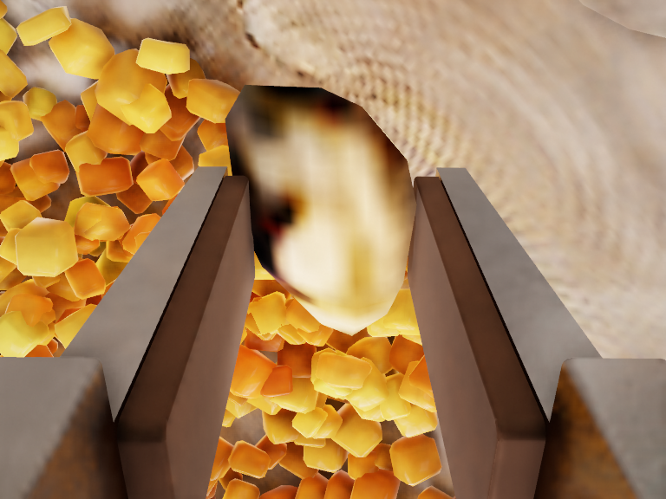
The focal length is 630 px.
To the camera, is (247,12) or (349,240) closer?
(349,240)

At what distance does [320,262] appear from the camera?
79 millimetres

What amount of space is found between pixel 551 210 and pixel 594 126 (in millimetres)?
21

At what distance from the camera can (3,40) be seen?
13.4 cm

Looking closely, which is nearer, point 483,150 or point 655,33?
point 655,33

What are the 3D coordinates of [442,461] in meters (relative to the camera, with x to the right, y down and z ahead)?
(0.028, 0.053, 0.159)

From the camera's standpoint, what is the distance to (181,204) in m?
0.07

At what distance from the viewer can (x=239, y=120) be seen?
7.7cm

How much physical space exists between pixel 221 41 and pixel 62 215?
0.254 feet

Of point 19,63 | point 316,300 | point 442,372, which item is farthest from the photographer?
point 19,63

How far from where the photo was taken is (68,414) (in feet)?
0.11

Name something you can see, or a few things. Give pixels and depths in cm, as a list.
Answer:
- vegetable cube (48, 253): 12.8 cm

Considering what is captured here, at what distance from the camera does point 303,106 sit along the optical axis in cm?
7.4

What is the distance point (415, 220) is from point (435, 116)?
0.04 meters

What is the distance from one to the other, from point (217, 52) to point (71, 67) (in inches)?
1.14

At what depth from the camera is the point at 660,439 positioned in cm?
3.1

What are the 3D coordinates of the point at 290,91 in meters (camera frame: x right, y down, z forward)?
(-0.005, -0.019, 0.075)

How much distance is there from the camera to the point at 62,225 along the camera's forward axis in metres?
0.13
